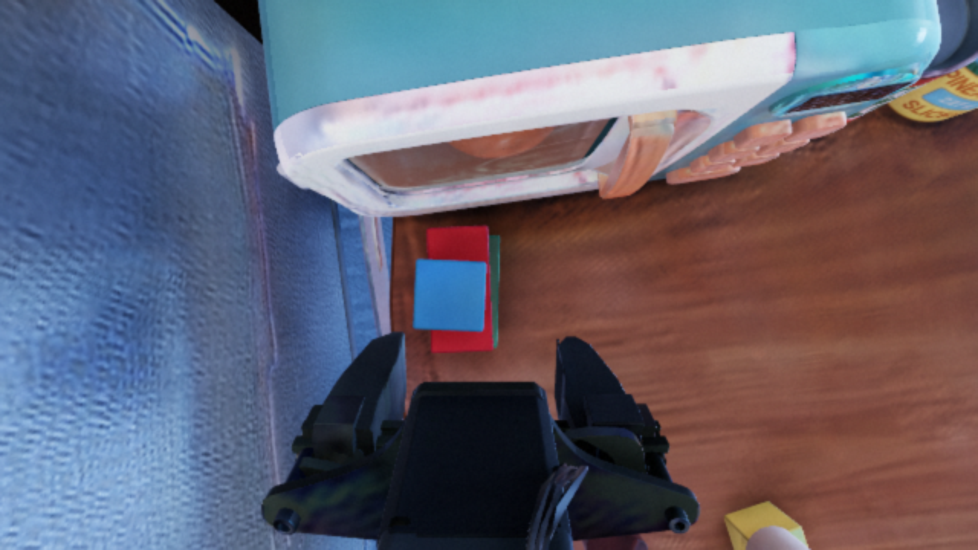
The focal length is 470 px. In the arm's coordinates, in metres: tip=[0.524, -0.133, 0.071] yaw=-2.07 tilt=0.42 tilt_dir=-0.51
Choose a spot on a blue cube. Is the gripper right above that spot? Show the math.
Blue cube: at (440, 287)
Spot straight below the gripper: (484, 343)
Offset right in the image ≈ -0.018 m
Offset up in the image ≈ 0.027 m
Image right, in the arm's axes = (cos(yaw), sin(yaw)) = (cos(-2.07), sin(-2.07)) = (-0.479, -0.878)
Image up, in the arm's axes = (-sin(yaw), cos(yaw)) = (0.878, -0.479)
Move = offset right × image right + offset up × image up = -0.018 × (-0.479, -0.878) + 0.027 × (0.878, -0.479) = (0.032, 0.003) m
New position = tip + move = (0.524, -0.133) + (0.032, 0.003) = (0.556, -0.130) m
Distance to move = √(0.032² + 0.003²) = 0.032 m
Lined up (within 0.02 m)? 0.032 ≥ 0.02, so no
